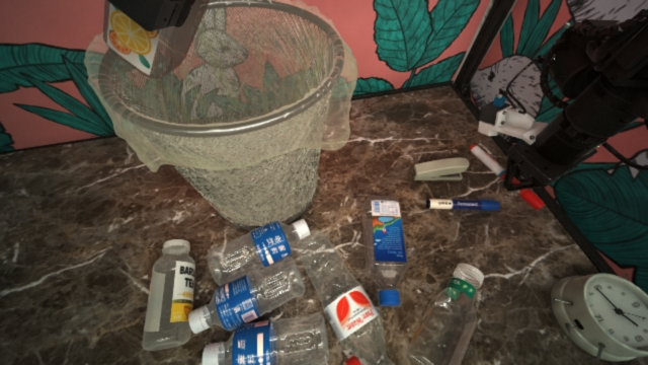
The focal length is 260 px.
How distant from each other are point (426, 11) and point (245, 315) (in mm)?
705

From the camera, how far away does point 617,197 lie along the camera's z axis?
47.3 centimetres

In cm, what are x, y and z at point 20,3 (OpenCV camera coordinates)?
(-48.4, -28.5, 42.1)

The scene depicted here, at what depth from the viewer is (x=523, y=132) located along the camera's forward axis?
1.232ft

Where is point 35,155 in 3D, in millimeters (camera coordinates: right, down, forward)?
(-626, -58, 573)

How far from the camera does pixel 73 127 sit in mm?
601

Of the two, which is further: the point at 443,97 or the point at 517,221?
the point at 443,97

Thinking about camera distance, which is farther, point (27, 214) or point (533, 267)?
point (27, 214)

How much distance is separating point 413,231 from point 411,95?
395mm

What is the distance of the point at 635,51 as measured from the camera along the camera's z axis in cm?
23.2

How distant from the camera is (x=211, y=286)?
432 millimetres

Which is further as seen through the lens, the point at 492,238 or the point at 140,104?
the point at 492,238

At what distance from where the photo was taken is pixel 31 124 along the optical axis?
0.571 metres

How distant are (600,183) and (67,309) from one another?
0.941m

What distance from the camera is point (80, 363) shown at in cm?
37.2

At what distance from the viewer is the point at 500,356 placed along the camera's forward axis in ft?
1.264

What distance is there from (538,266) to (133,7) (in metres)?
0.623
